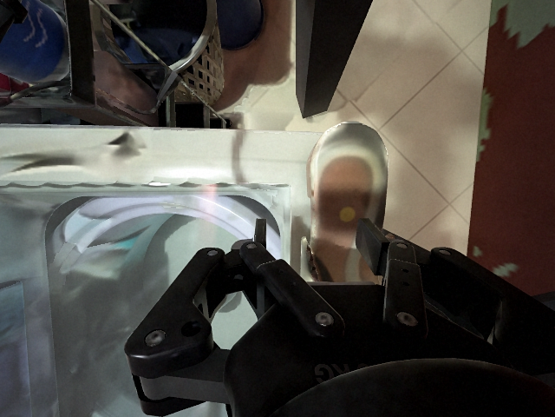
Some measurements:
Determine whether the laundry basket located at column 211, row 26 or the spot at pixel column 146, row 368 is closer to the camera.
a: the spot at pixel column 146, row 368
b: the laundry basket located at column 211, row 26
a
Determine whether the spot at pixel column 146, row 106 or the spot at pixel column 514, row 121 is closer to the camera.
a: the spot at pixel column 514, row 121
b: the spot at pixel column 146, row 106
b
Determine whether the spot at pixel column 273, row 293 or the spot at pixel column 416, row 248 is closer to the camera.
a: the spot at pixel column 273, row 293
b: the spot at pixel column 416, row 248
a
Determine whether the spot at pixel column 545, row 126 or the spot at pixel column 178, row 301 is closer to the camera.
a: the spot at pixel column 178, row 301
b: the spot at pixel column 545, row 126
a
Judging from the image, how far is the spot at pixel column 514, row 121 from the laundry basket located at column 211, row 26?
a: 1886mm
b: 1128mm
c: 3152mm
b
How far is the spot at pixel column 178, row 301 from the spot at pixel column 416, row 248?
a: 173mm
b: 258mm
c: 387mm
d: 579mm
d
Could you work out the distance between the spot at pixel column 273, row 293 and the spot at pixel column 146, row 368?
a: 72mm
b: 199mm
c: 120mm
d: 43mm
d
